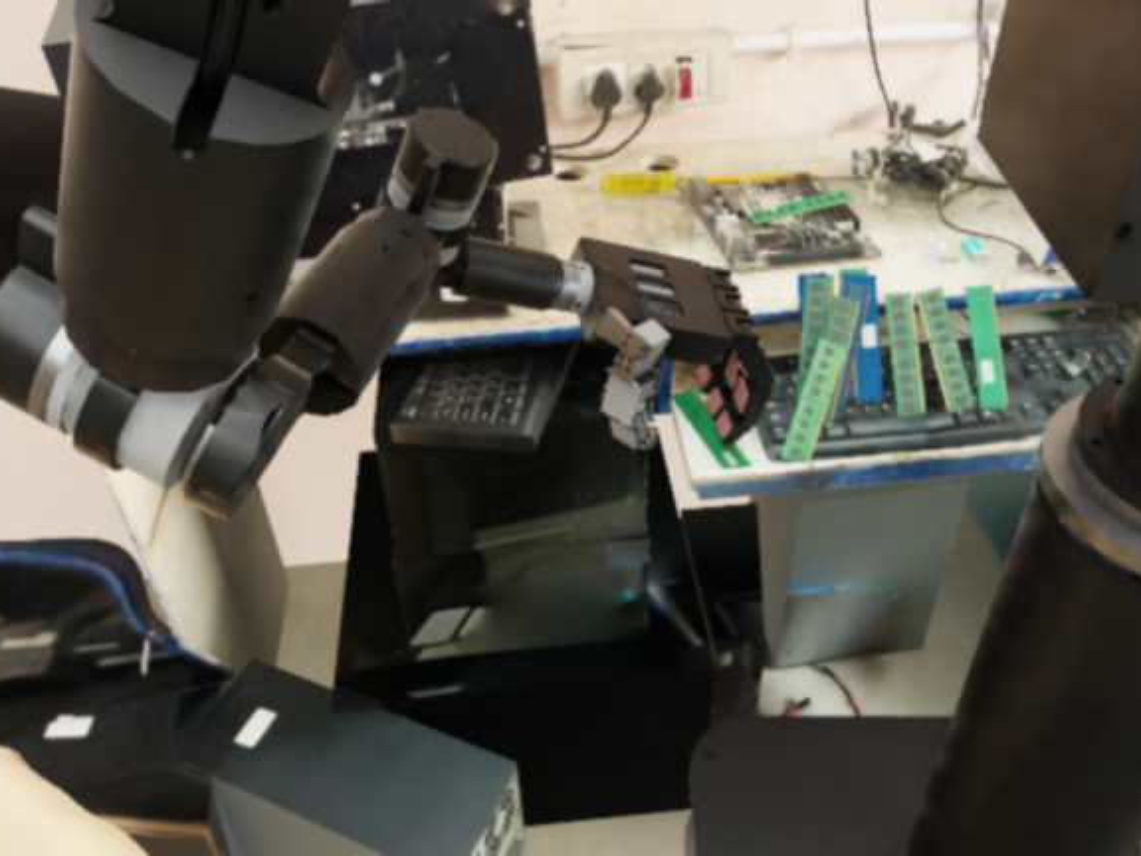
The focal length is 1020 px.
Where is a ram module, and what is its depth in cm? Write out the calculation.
Position in the image: (900, 310)
Edge pixels: (898, 293), (911, 415)
Span in the image = sqrt((911 - 898)^2 + (415 - 293)^2) = 123 px
Real span ≈ 13.1 cm
Depth = focal length * real span / span in the image = 1020 * 13.1 / 123 = 108.6 cm
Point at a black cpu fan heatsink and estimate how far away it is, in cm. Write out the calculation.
Position in the image: (918, 183)
Edge pixels: (881, 172), (954, 182)
Span in the image = sqrt((954 - 881)^2 + (182 - 172)^2) = 74 px
Real span ≈ 8.5 cm
Depth = focal length * real span / span in the image = 1020 * 8.5 / 74 = 117.2 cm
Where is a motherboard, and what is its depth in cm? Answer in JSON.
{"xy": [749, 248], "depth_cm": 115.7}
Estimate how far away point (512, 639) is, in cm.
132.0
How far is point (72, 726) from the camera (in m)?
1.283
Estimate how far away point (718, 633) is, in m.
1.340
